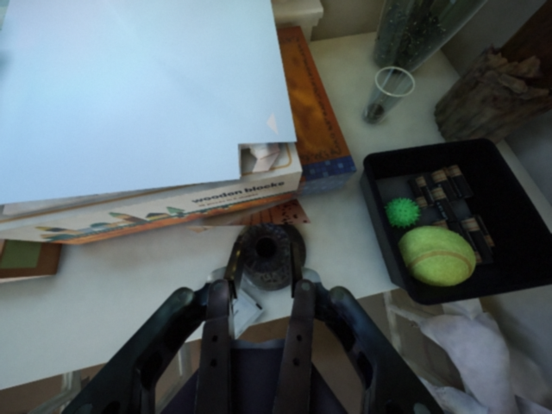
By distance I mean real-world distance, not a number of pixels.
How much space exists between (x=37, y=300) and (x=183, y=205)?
0.240 meters

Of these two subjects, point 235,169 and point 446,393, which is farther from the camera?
point 446,393

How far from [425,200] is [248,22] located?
0.310 meters

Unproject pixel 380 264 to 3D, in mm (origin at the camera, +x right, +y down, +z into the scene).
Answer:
(137, 75, 227)

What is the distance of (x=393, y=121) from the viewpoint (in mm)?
291

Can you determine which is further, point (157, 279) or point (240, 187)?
point (157, 279)

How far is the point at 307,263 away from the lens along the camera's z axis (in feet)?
0.744

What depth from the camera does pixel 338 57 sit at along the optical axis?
1.095ft

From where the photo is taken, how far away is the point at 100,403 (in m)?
0.064

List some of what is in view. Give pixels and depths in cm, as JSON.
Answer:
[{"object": "yellow green ball", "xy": [439, 250], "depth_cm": 17.1}, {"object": "battery", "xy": [454, 176], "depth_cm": 24.7}, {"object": "small glass", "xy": [385, 85], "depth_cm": 26.3}]

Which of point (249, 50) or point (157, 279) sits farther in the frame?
point (157, 279)

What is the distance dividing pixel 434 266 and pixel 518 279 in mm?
96

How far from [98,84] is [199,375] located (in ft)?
0.790

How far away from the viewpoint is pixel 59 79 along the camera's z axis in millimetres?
162

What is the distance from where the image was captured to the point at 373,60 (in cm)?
33.1

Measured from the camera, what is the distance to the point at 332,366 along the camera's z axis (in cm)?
108.4

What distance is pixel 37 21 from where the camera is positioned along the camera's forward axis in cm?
18.6

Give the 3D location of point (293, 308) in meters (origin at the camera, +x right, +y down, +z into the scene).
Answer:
(0.010, 0.055, 0.094)
